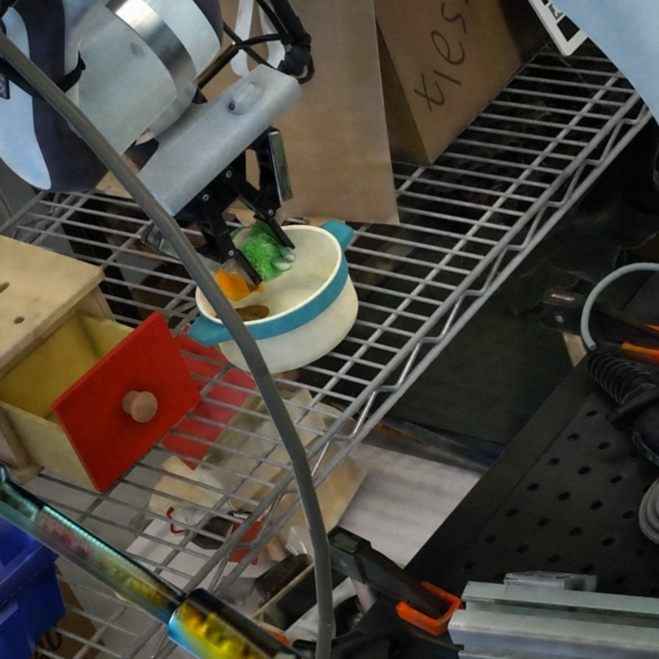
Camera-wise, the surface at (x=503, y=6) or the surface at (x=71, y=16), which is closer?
The surface at (x=71, y=16).
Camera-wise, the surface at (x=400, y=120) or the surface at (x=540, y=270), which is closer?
The surface at (x=400, y=120).
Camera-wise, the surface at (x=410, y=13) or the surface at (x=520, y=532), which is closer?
The surface at (x=520, y=532).
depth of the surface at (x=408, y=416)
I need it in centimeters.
Around 212cm.
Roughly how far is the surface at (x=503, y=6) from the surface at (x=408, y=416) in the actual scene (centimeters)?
Around 48cm.
